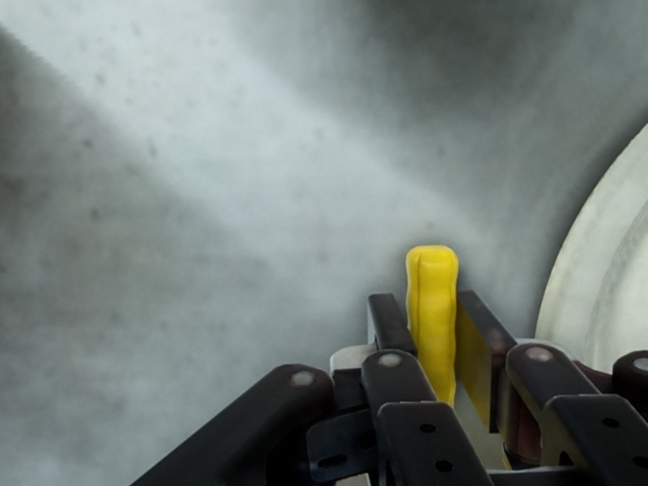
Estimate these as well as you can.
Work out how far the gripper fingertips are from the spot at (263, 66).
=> 8.3 cm
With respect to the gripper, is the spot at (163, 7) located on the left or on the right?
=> left
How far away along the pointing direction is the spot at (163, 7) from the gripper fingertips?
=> 0.6 cm
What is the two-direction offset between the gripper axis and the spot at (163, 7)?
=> left 6.9 cm; up 8.4 cm
